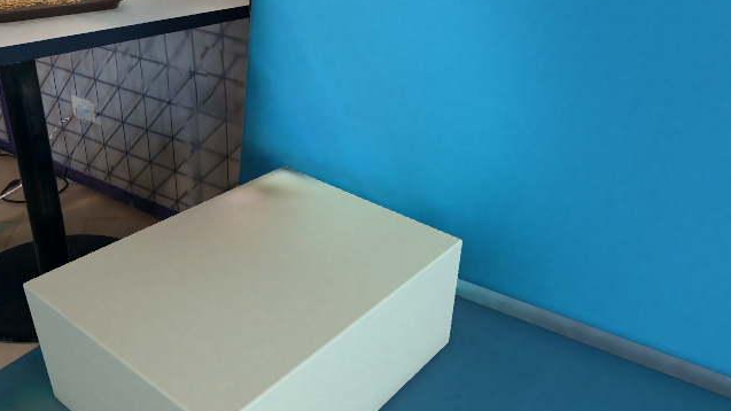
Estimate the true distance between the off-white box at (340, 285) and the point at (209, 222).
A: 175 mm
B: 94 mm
A
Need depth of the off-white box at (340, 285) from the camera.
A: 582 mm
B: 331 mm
A
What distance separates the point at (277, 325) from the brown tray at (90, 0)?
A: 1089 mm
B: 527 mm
A
